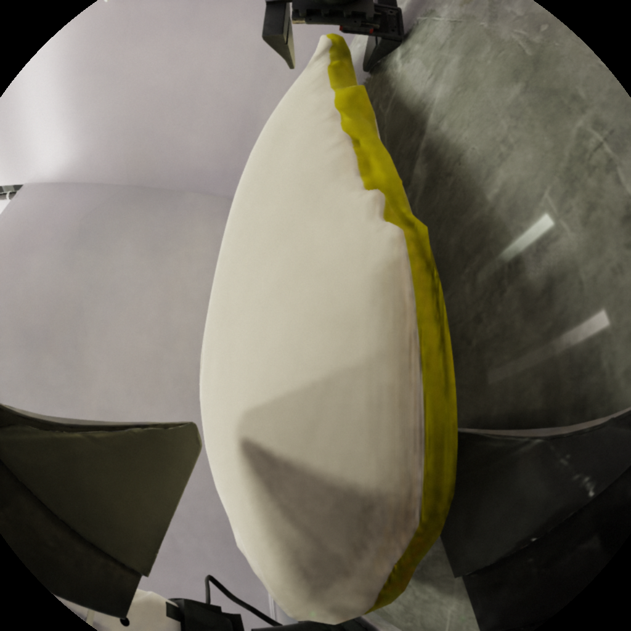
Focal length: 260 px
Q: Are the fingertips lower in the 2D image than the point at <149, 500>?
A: no
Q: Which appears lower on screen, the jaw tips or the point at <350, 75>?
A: the jaw tips
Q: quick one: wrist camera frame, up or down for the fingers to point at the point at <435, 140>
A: up
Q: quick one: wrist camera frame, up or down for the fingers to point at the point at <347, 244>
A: up
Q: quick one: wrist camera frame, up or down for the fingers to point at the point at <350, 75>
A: up
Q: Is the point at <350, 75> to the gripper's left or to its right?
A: right
